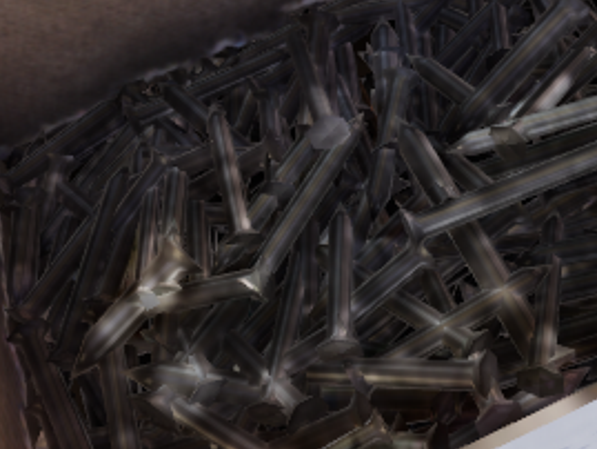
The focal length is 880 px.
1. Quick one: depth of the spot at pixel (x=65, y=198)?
around 128 mm
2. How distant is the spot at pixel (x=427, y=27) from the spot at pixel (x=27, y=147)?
around 61 mm
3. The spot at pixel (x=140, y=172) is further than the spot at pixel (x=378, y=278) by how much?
around 22 mm
